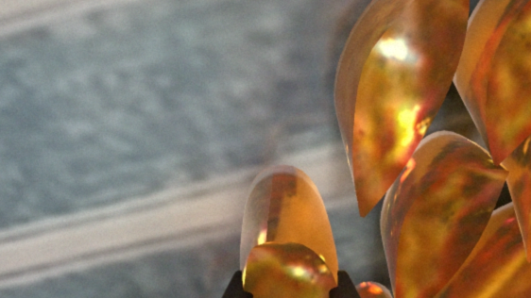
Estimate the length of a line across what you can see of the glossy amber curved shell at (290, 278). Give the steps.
True size ≈ 1.8 cm
Edges: (243, 278), (337, 278)
Size in pixels = 337 − 243 = 94 px
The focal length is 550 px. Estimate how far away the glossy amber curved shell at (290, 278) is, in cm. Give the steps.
Depth = focal length × true size ÷ size in pixels = 550 × 1.8 ÷ 94 = 10.5 cm
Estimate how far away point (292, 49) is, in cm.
15.0
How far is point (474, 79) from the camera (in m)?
0.133
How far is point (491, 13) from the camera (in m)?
0.132
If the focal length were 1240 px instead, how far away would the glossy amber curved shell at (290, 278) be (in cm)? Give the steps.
Depth = focal length × true size ÷ size in pixels = 1240 × 1.8 ÷ 94 = 23.7 cm
